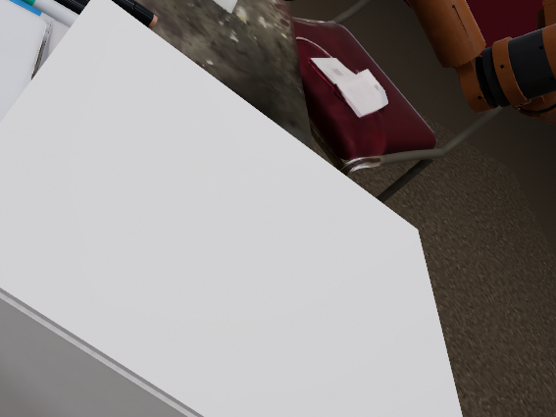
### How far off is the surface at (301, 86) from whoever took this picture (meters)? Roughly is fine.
About 0.93 meters.

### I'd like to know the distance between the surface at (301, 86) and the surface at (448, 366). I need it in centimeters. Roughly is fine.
About 77 centimeters.

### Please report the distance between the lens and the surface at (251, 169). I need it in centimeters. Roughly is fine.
About 20 centimeters.

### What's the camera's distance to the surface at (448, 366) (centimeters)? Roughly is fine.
About 19 centimeters.

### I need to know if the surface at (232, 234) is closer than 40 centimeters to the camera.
Yes.

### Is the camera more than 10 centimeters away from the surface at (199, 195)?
Yes.

